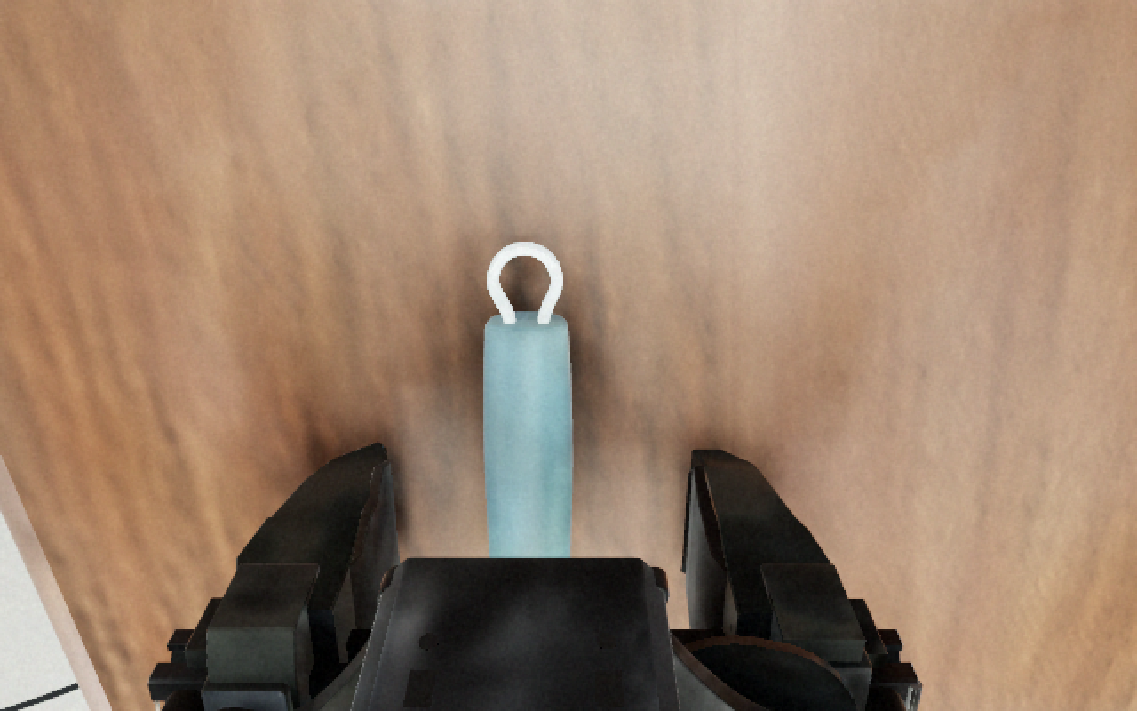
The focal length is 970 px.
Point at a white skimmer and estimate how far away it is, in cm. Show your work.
Location: (539, 361)
Endpoints: (483, 399), (571, 399)
Span in pixels = 571 - 483 = 88 px
True span ≈ 1.4 cm
Depth = focal length * true span / span in pixels = 970 * 1.4 / 88 = 15.4 cm
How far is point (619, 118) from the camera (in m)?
0.138
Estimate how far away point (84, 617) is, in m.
0.185
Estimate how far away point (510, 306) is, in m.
0.146
